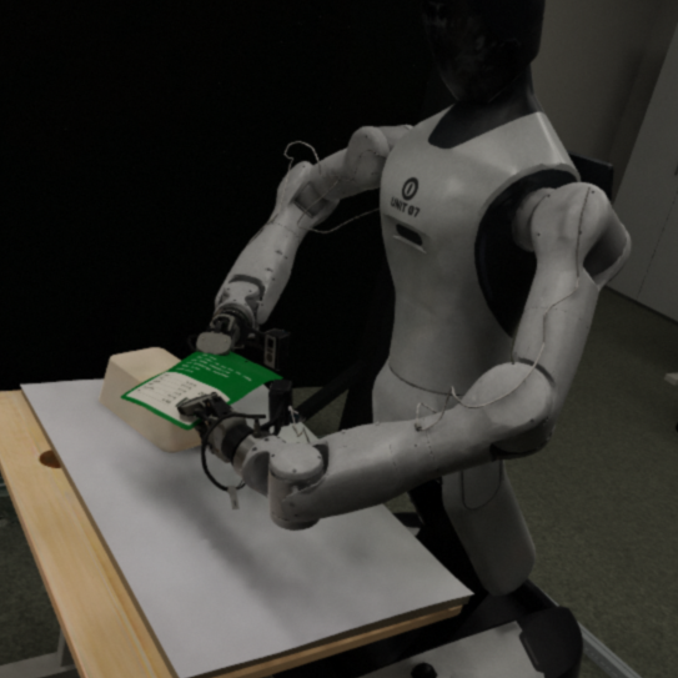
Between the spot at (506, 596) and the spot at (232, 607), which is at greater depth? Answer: The spot at (506, 596)
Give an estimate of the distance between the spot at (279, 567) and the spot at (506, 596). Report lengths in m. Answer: 0.96 meters
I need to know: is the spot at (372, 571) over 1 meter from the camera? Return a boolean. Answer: True
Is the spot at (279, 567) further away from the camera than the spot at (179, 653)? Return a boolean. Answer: True
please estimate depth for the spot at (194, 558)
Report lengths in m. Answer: 1.28 meters
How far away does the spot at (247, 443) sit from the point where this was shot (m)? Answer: 1.18 meters
